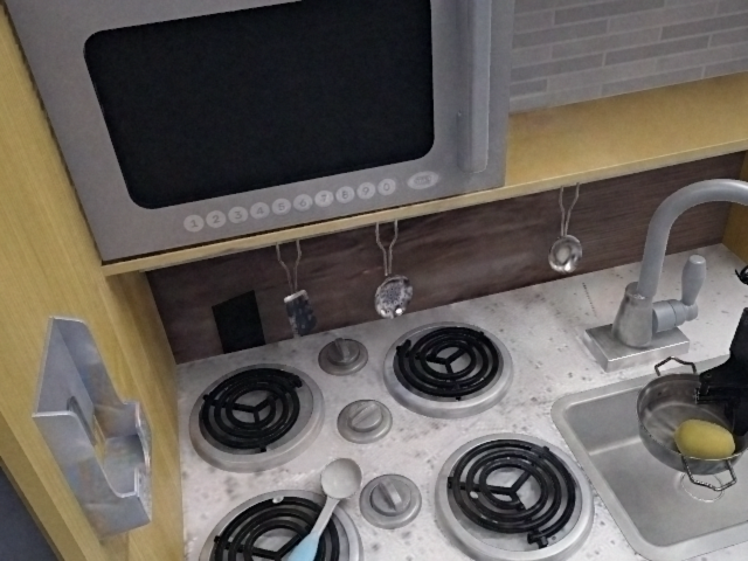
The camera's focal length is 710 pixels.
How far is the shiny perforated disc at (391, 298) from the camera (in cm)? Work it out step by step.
Actual span: about 4.7 cm
Edge pixels: (383, 316), (403, 275)
Span in the image = sqrt((403 - 383)^2 + (316 - 275)^2) = 46 px
Depth = focal length * actual span / span in the image = 710 * 4.7 / 46 = 72.5 cm
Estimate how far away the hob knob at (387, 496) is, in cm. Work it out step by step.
Actual span: about 3.4 cm
Edge pixels: (371, 496), (411, 496)
Span in the image = 411 - 371 = 40 px
Depth = focal length * actual span / span in the image = 710 * 3.4 / 40 = 60.4 cm
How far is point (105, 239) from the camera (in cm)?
50.6
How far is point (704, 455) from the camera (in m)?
0.590
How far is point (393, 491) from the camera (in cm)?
60.6
